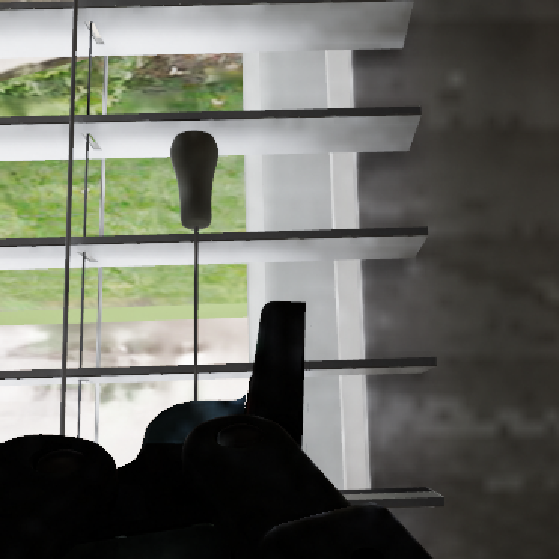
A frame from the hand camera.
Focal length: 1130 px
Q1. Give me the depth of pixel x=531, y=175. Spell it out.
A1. Four hundred forty-five millimetres.

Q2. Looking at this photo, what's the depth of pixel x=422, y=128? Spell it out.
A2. Four hundred fifty-one millimetres.

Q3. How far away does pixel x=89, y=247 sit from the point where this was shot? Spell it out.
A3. Three hundred seventy-nine millimetres.

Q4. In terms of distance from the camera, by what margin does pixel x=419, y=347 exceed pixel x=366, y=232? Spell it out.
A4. Fifty-six millimetres.

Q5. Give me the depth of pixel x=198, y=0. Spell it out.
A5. Three hundred ninety-eight millimetres.

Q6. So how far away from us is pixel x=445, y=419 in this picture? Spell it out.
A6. Four hundred twenty millimetres.

